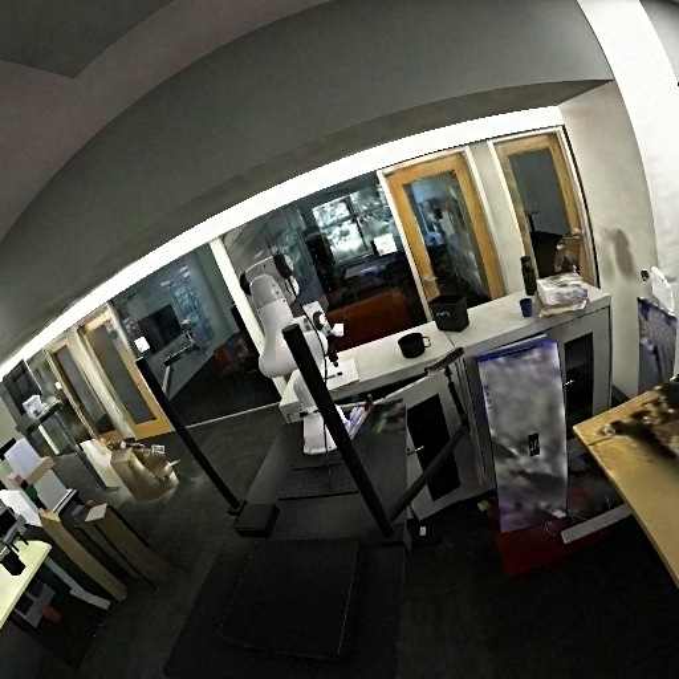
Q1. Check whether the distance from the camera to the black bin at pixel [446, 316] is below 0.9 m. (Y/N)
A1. N

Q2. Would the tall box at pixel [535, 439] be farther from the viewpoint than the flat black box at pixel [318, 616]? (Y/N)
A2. Y

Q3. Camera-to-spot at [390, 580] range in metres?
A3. I'd say 0.646 m.

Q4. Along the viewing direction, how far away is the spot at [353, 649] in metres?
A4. The depth is 0.498 m.

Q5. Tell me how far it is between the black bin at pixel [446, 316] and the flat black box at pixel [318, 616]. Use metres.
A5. I'd say 1.435 m.

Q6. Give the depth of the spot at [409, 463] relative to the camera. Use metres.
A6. Approximately 1.612 m.

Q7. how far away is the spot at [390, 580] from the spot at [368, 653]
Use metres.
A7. Close to 0.197 m.

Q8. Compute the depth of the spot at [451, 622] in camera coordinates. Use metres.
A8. Estimated at 1.143 m.

